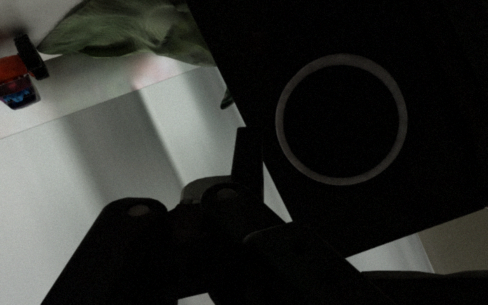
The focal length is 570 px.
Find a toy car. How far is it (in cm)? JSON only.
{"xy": [15, 81], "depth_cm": 41.1}
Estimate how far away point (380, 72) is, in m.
0.174
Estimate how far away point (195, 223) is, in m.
0.121
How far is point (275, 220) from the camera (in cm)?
11.1
